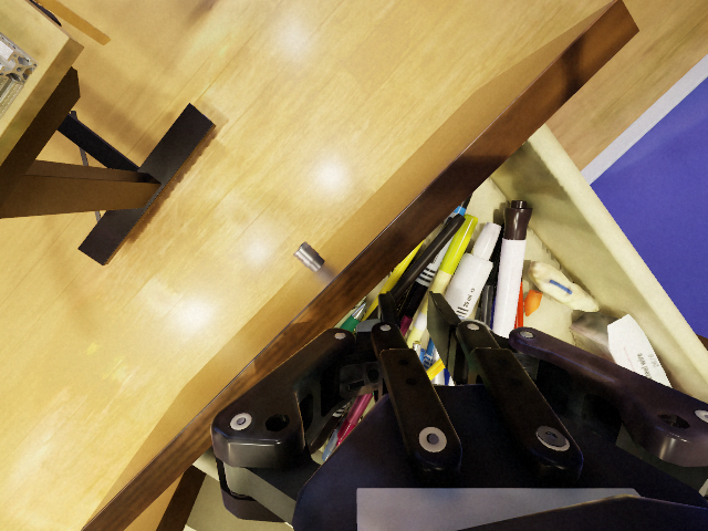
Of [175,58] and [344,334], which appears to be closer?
[344,334]

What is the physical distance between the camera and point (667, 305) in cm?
20.2

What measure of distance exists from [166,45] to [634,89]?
1.717 m

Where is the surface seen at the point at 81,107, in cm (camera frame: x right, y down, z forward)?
(-92.1, -53.2, 103.1)

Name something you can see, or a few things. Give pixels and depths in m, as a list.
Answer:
- yellow highlighter [462, 235]: 0.239 m
- dark grey pen [487, 306]: 0.250 m
- white marker [512, 280]: 0.238 m
- white correction pen [469, 266]: 0.238 m

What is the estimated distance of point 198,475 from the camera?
22.9 centimetres

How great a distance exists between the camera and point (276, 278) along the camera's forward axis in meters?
1.240

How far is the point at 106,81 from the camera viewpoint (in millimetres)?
1019

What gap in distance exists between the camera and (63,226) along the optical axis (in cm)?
111.8

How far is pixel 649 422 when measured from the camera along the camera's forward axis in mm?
75

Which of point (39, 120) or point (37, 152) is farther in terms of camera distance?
point (37, 152)

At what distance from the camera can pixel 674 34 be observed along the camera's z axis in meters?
1.148

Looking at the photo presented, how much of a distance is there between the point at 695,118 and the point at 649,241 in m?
0.567

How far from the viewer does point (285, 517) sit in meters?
0.070

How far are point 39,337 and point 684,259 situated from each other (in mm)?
2104

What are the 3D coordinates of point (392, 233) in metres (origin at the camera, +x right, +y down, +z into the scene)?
(0.017, -0.014, 0.135)

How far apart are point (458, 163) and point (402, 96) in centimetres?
114.6

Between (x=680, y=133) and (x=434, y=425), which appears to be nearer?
(x=434, y=425)
